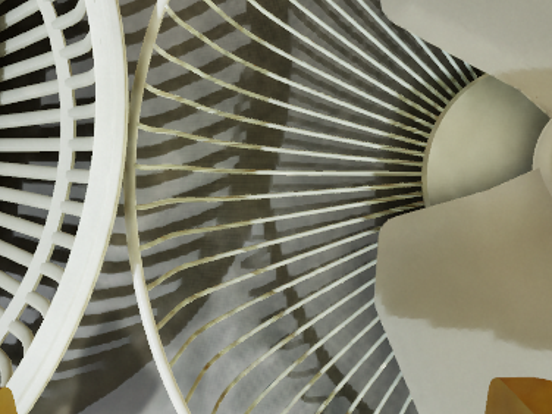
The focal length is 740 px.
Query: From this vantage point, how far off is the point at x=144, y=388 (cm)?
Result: 22.4 centimeters.
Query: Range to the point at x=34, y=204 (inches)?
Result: 8.1 inches.
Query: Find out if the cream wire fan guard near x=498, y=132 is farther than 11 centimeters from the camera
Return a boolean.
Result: True
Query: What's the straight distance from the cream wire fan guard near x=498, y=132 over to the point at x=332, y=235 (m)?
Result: 0.059 meters.
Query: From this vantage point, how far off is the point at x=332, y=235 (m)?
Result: 0.230 meters.
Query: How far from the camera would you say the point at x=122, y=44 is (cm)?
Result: 16.4 centimeters.
